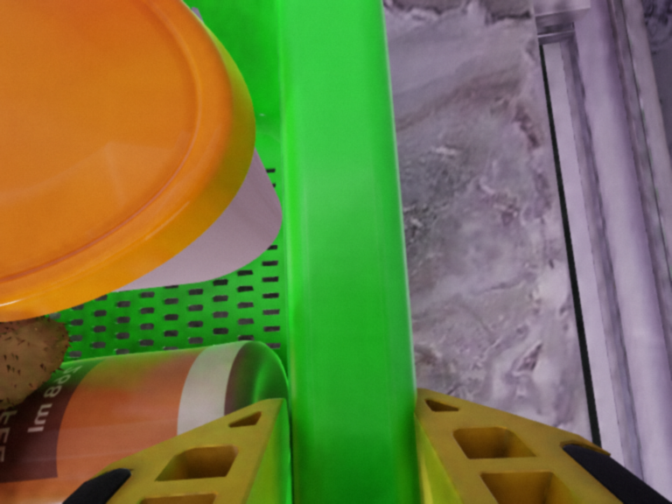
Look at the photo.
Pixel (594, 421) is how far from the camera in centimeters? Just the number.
21.9

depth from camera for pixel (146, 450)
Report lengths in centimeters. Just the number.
6.7

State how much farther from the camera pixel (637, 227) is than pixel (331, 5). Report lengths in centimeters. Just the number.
13.6

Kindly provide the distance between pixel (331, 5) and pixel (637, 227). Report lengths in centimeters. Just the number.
22.3

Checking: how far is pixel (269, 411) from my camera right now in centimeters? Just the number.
8.0

